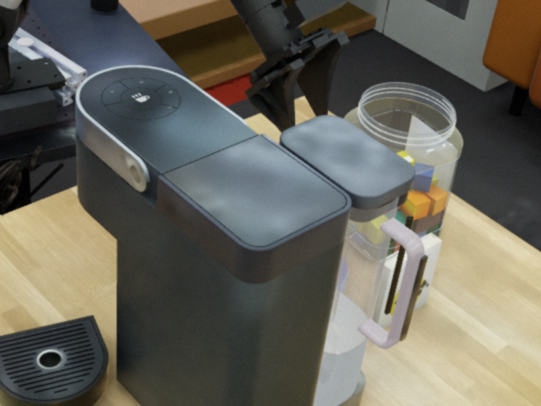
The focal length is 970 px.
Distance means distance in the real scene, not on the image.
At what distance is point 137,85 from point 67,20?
755 millimetres

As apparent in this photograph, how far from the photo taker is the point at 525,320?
1.172m

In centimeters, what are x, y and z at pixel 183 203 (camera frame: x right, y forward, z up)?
(-7.1, 79.7, 0.0)

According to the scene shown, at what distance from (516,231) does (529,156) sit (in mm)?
373

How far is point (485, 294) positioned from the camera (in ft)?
3.944

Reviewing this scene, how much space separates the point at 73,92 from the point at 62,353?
0.499 metres

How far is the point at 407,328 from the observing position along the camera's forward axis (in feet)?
2.961

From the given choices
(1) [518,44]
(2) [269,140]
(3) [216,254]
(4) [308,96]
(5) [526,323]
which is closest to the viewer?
(3) [216,254]

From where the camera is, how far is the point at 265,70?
121.6 centimetres

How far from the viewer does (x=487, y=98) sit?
9.982 ft

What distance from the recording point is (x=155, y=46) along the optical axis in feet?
5.214

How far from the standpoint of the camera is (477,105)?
9.854 feet

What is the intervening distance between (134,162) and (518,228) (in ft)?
6.108

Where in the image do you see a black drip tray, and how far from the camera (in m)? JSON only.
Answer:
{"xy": [72, 370], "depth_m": 1.000}

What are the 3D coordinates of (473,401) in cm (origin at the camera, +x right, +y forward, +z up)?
(22.3, 106.2, -21.7)

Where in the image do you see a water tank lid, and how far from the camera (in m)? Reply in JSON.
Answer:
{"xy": [385, 181], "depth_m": 0.843}

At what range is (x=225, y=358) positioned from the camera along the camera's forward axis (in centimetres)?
83.6

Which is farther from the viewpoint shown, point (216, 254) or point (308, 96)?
point (308, 96)

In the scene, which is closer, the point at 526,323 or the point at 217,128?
the point at 217,128

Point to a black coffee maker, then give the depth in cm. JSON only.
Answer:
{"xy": [202, 184], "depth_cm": 81.1}
